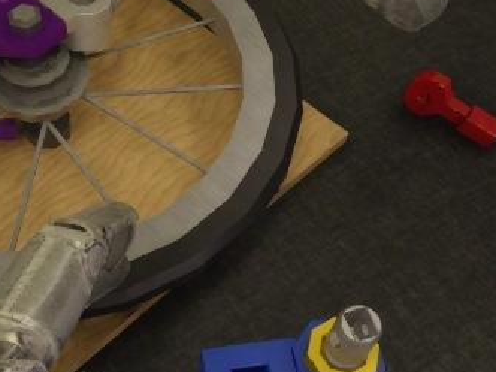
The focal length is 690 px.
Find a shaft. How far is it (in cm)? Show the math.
Location: (348, 339)
Edges: (332, 325), (370, 351)
Size in the image = √((370 − 332)² + (351 − 325)²) = 46 px
True size ≈ 1.6 cm
Distance = focal length × true size / size in the image = 690 × 1.6 / 46 = 24.0 cm
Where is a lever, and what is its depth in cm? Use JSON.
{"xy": [465, 121], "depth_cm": 39.5}
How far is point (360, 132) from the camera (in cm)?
40.8
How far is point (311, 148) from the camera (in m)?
0.391
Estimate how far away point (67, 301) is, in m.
0.173
